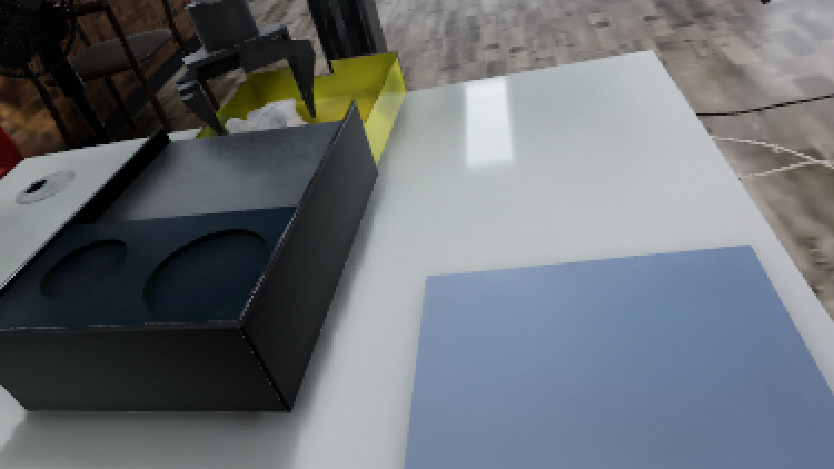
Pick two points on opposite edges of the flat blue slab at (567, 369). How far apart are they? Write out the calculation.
Actual size ≈ 20.9 cm
Edges: (413, 373), (816, 364)
Size in the image = sqrt((816 - 413)^2 + (373 - 364)^2) = 403 px
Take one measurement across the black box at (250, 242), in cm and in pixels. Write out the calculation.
Actual size ≈ 42.0 cm
Edges: (83, 410), (406, 87)
Size in the image = sqrt((406 - 83)^2 + (410 - 87)^2) = 457 px
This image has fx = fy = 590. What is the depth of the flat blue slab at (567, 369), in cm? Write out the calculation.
Distance = focal length * actual size / size in the image = 590 * 20.9 / 403 = 30.6 cm
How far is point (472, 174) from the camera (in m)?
0.521
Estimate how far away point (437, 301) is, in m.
0.388
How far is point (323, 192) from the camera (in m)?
0.427
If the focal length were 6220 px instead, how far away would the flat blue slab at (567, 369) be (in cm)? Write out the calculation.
Distance = focal length * actual size / size in the image = 6220 * 20.9 / 403 = 322.6 cm
